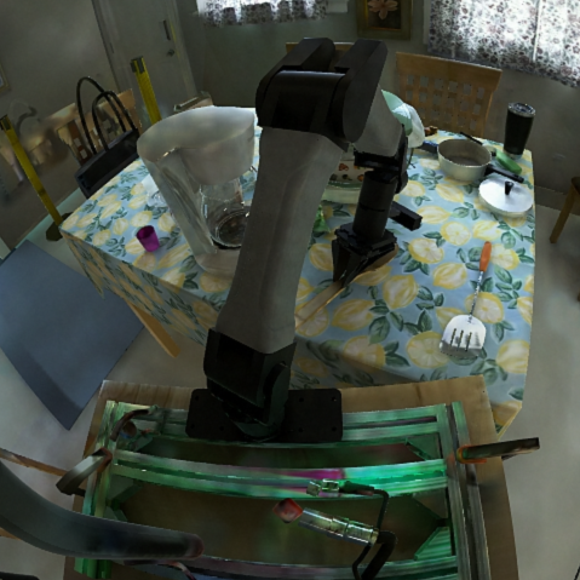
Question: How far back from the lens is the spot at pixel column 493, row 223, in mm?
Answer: 727 mm

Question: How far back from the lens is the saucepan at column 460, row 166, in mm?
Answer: 800 mm

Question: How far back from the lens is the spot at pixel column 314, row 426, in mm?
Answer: 404 mm

